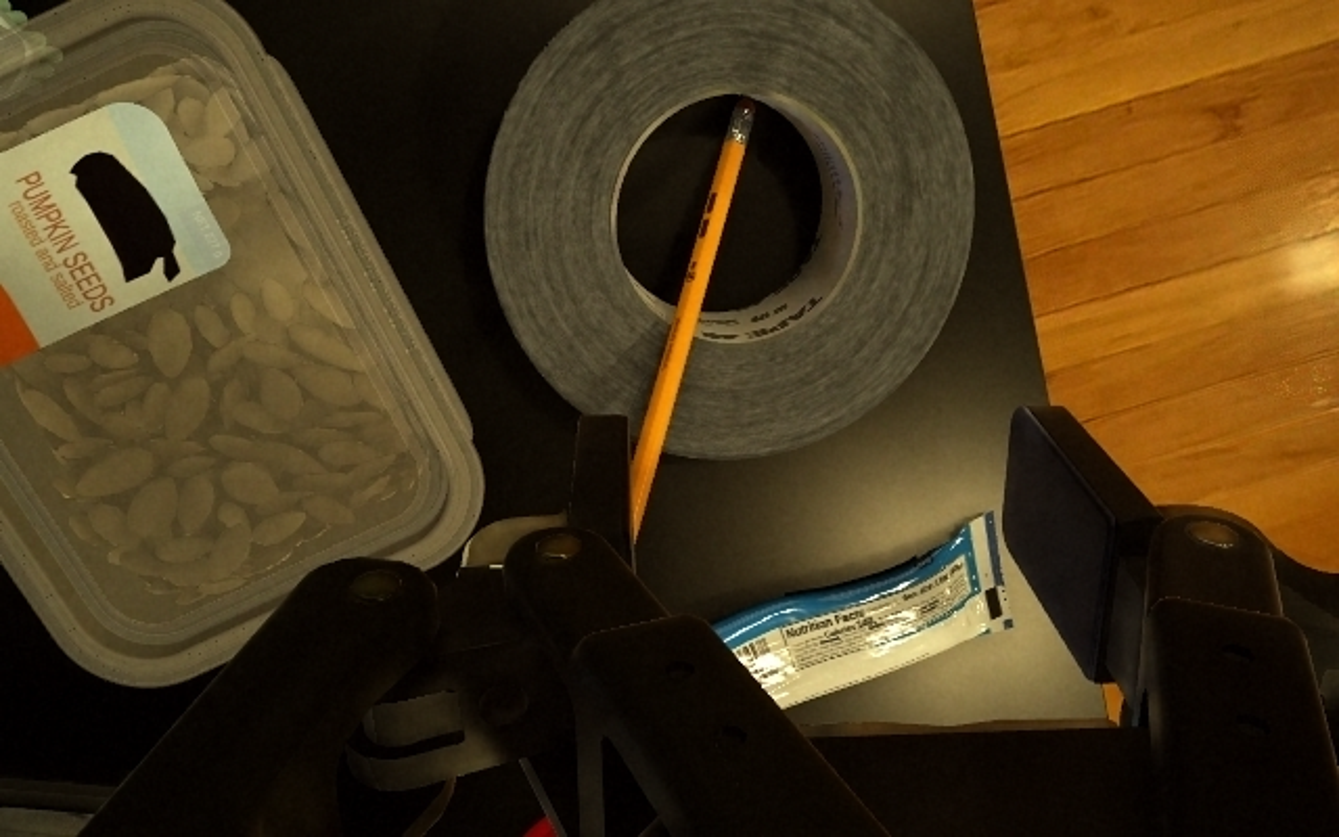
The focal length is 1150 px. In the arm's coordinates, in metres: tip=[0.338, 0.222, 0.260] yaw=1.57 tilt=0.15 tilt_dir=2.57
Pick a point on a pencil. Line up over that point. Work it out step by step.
Pencil: at (666, 390)
Spot straight below the gripper: (656, 243)
Error right in the image ≈ -0.003 m
Error up in the image ≈ -0.036 m
Image right, in the arm's axes = (cos(yaw), sin(yaw)) = (cos(1.57), sin(1.57)) = (0.001, 1.000)
Image up, in the arm's axes = (-sin(yaw), cos(yaw)) = (-1.000, 0.001)
Move = error right × image right + error up × image up = -0.003 × (0.001, 1.000) + (-0.036) × (-1.000, 0.001) = (0.036, -0.003) m
Goal = tip + move = (0.338, 0.222) + (0.036, -0.003) = (0.374, 0.219) m
Length of the move = √(0.036² + (-0.003)²) = 0.036 m
Lined up to begin with (within 0.02 m)? 0.036 ≥ 0.02, so no
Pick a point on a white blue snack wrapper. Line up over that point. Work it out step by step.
White blue snack wrapper: at (948, 603)
Spot straight below the gripper: (656, 243)
Error right in the image ≈ 0.111 m
Error up in the image ≈ -0.139 m
Image right, in the arm's axes = (cos(yaw), sin(yaw)) = (cos(1.57), sin(1.57)) = (0.001, 1.000)
Image up, in the arm's axes = (-sin(yaw), cos(yaw)) = (-1.000, 0.001)
Move = error right × image right + error up × image up = 0.111 × (0.001, 1.000) + (-0.139) × (-1.000, 0.001) = (0.139, 0.111) m
Goal = tip + move = (0.338, 0.222) + (0.139, 0.111) = (0.477, 0.333) m
Length of the move = √(0.139² + 0.111²) = 0.178 m
Lined up to begin with (within 0.02 m)? 0.178 ≥ 0.02, so no
